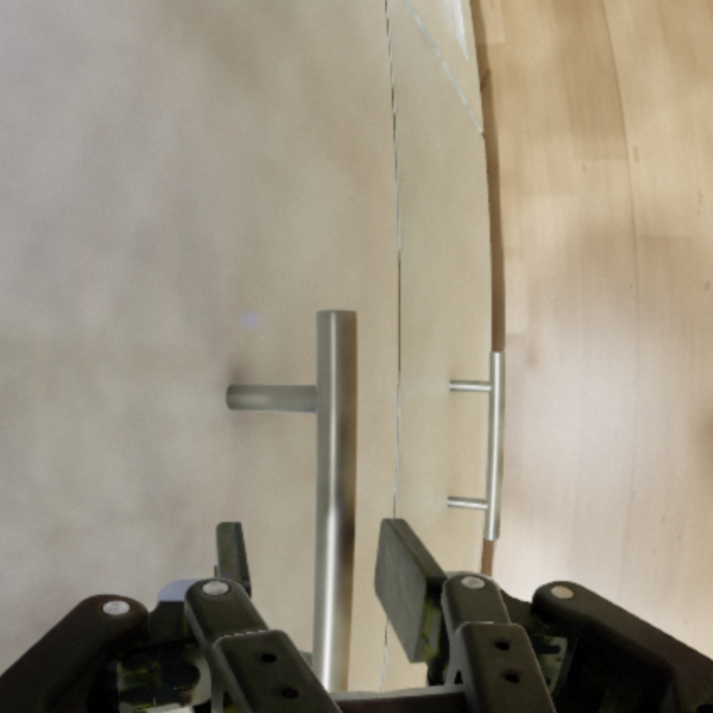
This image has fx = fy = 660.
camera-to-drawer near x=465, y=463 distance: 52 cm
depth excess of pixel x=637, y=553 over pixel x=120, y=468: 52 cm
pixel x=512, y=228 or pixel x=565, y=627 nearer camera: pixel x=565, y=627
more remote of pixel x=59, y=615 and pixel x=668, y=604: pixel x=668, y=604
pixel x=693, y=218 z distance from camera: 66 cm
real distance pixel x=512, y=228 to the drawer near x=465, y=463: 33 cm
